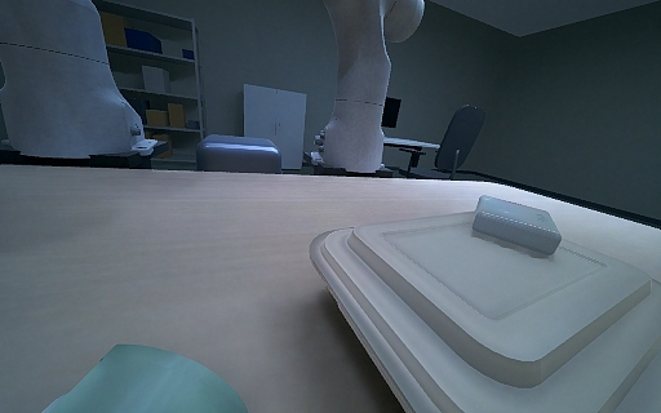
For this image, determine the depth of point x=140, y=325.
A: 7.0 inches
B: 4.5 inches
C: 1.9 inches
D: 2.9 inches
B
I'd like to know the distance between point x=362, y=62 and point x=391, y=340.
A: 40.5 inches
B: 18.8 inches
B
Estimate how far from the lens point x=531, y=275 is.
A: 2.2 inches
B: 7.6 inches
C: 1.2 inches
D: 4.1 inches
D
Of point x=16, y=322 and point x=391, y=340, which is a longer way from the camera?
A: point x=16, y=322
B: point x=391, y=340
A
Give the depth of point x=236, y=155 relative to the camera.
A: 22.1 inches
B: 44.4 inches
A
